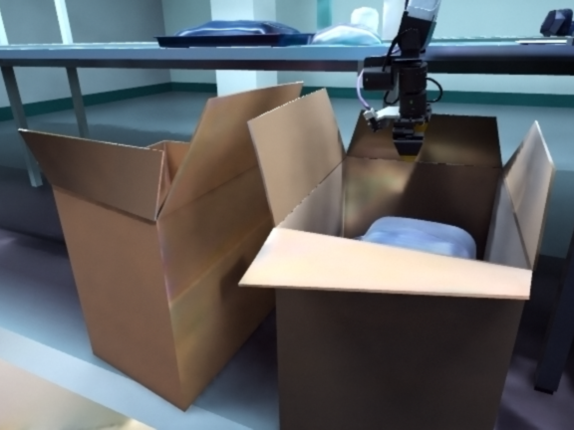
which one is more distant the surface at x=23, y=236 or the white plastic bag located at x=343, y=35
surface at x=23, y=236
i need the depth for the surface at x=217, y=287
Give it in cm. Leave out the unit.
98.4
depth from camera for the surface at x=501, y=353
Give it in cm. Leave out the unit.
63.9
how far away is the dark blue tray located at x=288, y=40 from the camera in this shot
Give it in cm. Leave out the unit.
116.8
